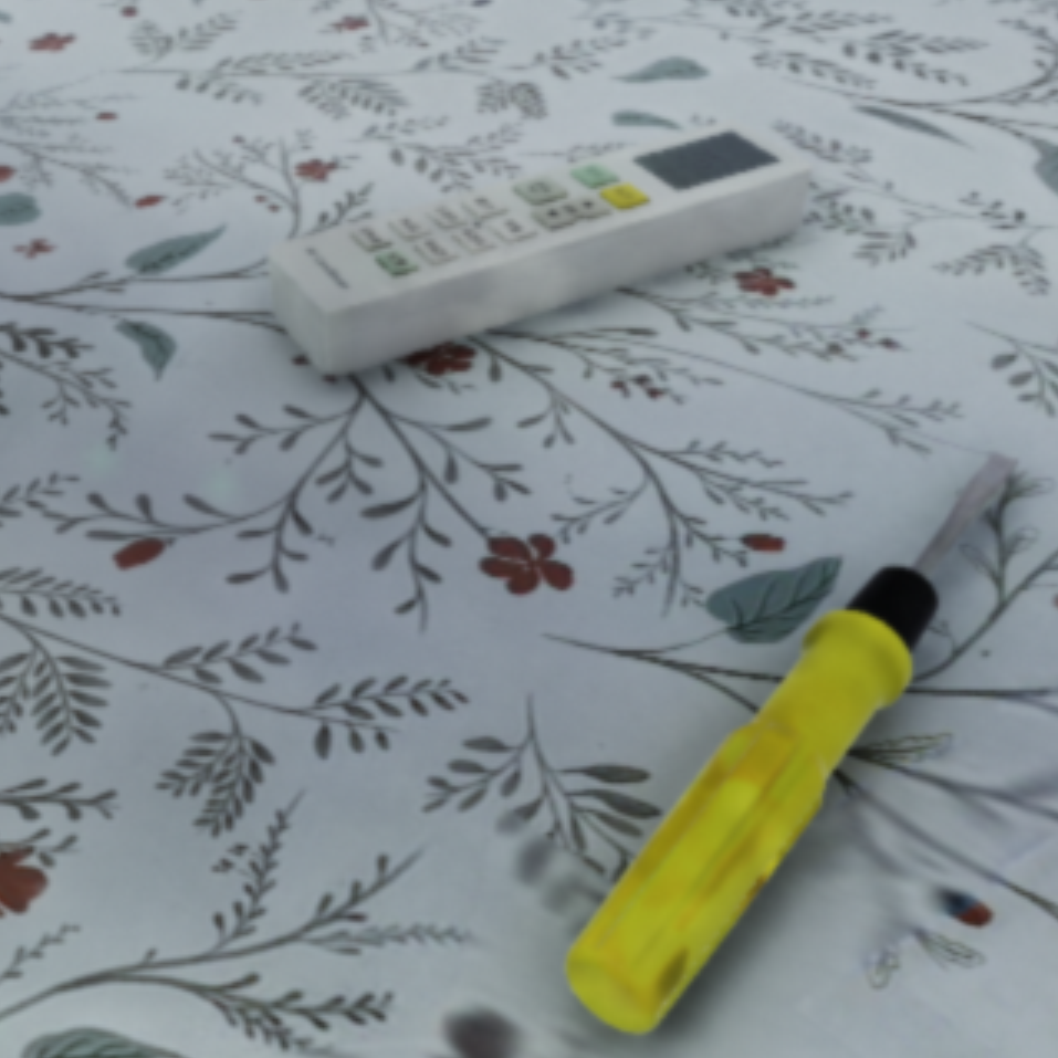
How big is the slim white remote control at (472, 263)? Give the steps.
Physical size: about 14.9 cm
Edges: (277, 318), (812, 170)
Apparent size = sqrt((812 - 277)^2 + (318 - 170)^2) = 555 px
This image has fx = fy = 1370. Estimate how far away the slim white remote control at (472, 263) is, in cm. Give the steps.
Distance from the camera = focal length * physical size / apparent size = 1370 * 14.9 / 555 = 36.8 cm
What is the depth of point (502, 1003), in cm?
20.7
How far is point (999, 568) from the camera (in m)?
0.276
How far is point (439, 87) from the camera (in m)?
0.455
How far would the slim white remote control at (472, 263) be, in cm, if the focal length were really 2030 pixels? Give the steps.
Distance from the camera = focal length * physical size / apparent size = 2030 * 14.9 / 555 = 54.5 cm
